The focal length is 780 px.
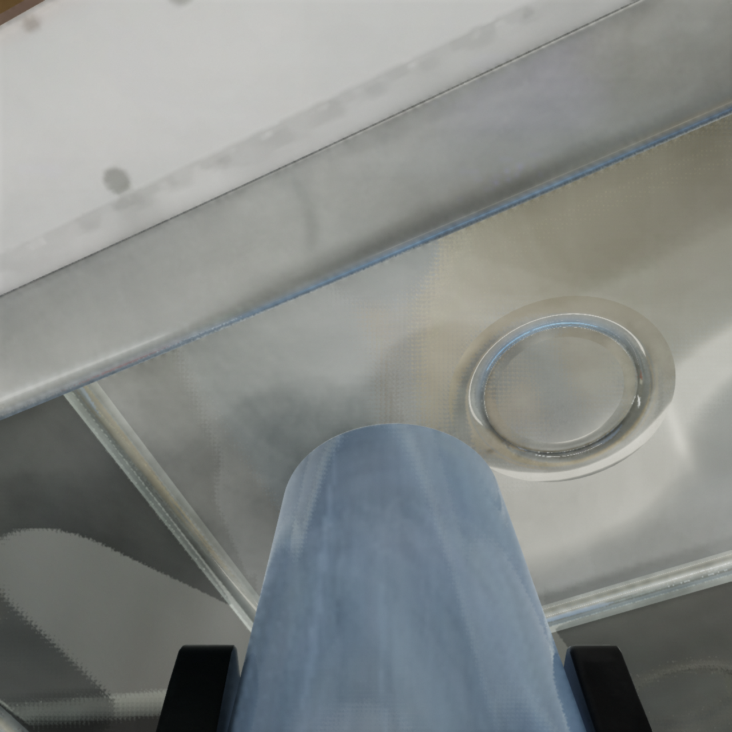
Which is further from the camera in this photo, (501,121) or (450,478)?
(450,478)

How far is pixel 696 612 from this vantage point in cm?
21.0

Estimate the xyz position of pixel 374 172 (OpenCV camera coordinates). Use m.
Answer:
(0.001, -0.022, 0.089)

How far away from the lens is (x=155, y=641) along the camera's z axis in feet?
0.611

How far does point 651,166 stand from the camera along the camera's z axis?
159 millimetres

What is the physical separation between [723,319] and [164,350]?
13.1 centimetres

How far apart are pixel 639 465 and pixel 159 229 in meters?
0.147

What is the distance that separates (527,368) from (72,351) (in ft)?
0.376

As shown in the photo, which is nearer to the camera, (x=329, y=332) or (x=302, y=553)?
(x=302, y=553)

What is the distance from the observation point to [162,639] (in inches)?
7.43

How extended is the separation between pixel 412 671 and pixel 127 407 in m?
0.127

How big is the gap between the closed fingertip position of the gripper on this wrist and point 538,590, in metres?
0.123

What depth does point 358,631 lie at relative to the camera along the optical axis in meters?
0.089

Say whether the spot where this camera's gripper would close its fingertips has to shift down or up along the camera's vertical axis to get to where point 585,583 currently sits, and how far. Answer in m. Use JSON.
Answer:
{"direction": "down", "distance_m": 0.020}

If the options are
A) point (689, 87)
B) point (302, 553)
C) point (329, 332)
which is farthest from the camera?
point (329, 332)

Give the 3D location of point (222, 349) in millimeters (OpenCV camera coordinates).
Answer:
(-33, -4, 182)

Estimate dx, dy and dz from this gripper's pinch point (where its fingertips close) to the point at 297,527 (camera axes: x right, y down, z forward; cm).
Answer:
(-1.5, -1.9, 0.3)

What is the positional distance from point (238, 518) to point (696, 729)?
0.125 metres

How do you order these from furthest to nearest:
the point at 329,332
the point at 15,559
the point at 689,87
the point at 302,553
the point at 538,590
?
1. the point at 538,590
2. the point at 329,332
3. the point at 15,559
4. the point at 302,553
5. the point at 689,87

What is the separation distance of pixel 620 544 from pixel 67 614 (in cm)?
14.1

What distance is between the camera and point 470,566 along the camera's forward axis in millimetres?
99

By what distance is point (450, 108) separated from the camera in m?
0.086

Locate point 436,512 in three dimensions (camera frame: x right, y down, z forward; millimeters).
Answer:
(10, 20, 107)

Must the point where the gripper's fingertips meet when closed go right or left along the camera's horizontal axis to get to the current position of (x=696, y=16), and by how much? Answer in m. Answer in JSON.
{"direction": "right", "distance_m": 0.029}

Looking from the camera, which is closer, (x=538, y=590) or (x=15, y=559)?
(x=15, y=559)

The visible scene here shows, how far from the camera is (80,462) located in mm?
181

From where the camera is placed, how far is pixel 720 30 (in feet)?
0.265
